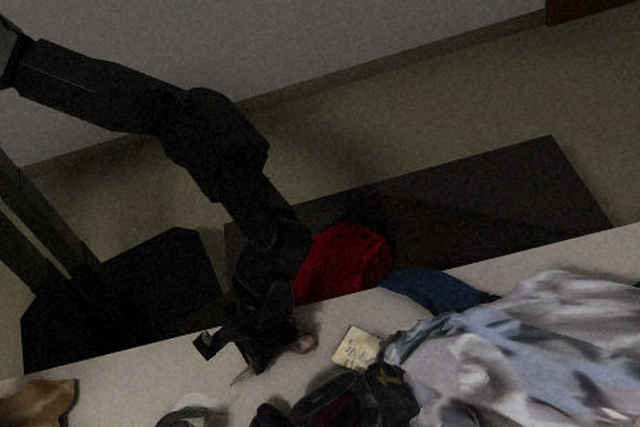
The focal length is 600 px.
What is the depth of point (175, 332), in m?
1.354
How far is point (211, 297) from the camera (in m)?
1.663
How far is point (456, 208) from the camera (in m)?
1.444
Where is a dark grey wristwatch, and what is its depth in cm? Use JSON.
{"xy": [160, 423], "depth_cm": 88.1}
